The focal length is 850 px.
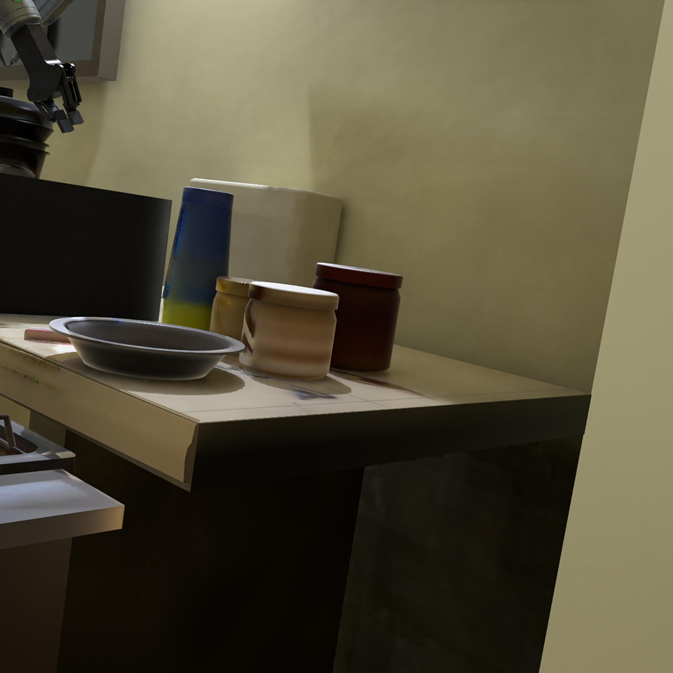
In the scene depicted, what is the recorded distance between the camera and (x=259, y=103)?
5.680ft

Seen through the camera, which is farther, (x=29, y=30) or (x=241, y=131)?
(x=241, y=131)

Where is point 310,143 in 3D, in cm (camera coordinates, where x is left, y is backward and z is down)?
(4.9, -162.9, -36.9)

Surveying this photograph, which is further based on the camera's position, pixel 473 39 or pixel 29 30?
pixel 473 39

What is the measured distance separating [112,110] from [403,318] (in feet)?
3.465

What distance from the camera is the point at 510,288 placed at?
132.6 centimetres

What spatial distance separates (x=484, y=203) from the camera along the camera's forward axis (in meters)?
1.361

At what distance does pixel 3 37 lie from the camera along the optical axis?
2.462 metres

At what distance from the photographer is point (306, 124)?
5.373 feet

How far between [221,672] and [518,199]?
2.881 feet

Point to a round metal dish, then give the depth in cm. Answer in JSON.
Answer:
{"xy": [164, 352], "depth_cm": 82.2}

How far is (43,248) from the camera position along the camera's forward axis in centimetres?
116.6

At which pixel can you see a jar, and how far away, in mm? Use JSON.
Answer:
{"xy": [292, 345], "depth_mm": 971}

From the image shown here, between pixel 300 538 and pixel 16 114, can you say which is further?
pixel 16 114

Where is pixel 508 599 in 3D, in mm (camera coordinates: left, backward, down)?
(-267, -1319, 407)

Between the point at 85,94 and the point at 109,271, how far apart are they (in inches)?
44.45

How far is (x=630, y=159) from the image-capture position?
1198 mm

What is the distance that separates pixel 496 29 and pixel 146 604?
1025mm

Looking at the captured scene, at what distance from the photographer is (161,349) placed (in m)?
0.824
